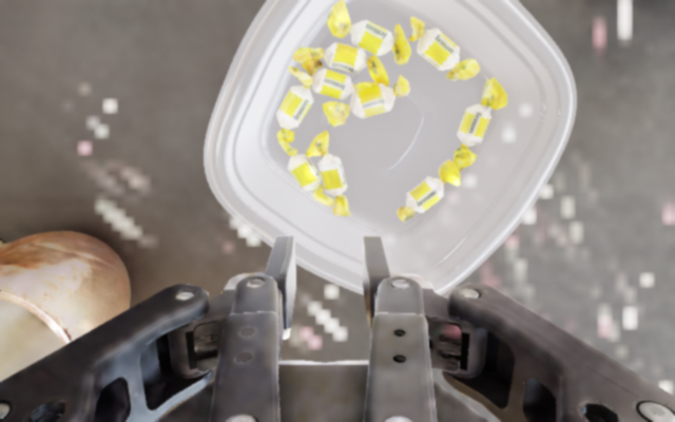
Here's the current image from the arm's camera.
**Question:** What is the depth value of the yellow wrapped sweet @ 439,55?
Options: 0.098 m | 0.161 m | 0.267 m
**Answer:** 0.267 m

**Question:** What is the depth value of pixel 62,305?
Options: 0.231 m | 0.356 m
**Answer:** 0.231 m

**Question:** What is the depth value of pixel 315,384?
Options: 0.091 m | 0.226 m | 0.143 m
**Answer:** 0.091 m

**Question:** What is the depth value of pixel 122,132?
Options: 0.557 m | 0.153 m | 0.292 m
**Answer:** 0.292 m

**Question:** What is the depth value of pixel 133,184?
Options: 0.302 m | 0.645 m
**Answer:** 0.302 m

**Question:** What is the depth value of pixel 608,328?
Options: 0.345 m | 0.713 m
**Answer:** 0.345 m

